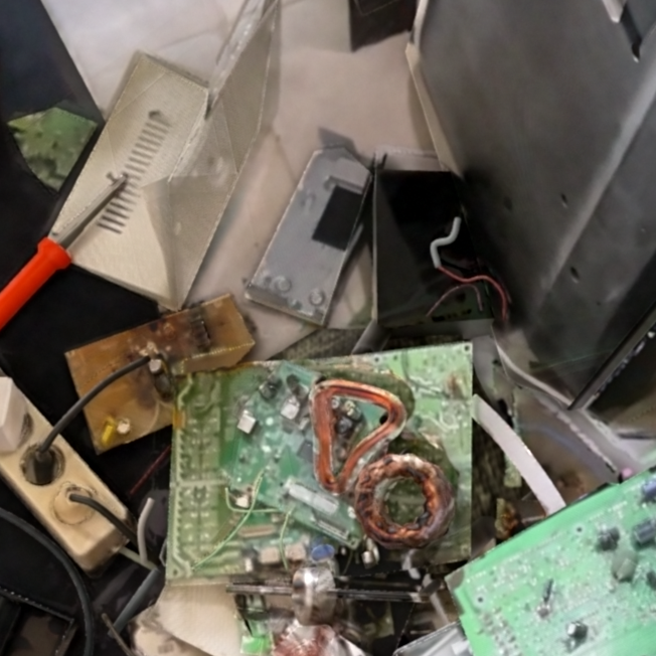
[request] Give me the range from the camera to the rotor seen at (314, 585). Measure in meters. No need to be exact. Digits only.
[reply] 1.2
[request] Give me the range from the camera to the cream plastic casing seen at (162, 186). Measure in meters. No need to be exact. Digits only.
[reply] 1.6
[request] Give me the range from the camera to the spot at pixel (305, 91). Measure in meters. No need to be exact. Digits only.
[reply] 1.6
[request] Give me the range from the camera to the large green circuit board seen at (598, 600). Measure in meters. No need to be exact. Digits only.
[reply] 0.9
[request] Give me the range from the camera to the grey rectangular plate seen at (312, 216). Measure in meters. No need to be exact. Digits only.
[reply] 1.5
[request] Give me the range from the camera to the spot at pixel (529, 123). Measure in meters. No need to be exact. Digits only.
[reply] 1.3
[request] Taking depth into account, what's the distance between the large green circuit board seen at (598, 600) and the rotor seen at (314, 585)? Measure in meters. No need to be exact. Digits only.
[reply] 0.3
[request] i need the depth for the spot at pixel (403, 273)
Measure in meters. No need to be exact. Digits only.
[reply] 1.5
